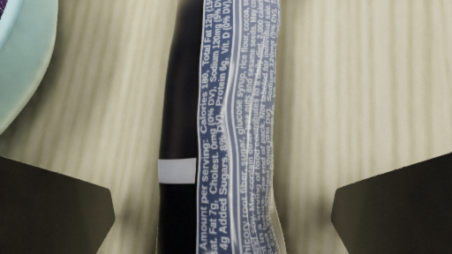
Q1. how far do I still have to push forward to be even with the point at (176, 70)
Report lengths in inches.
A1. 0.4 in

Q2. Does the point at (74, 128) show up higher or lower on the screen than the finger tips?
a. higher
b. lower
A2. a.

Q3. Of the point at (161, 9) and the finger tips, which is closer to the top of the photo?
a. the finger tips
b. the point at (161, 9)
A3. b.

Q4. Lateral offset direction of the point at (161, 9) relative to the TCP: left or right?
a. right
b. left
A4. b.

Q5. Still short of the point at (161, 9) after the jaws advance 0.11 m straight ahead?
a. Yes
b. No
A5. b.

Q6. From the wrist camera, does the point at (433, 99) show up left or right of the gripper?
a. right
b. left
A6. a.

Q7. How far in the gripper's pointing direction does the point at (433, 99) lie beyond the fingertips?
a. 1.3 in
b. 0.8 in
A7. b.

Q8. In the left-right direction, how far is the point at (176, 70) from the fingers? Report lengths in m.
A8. left by 0.013 m

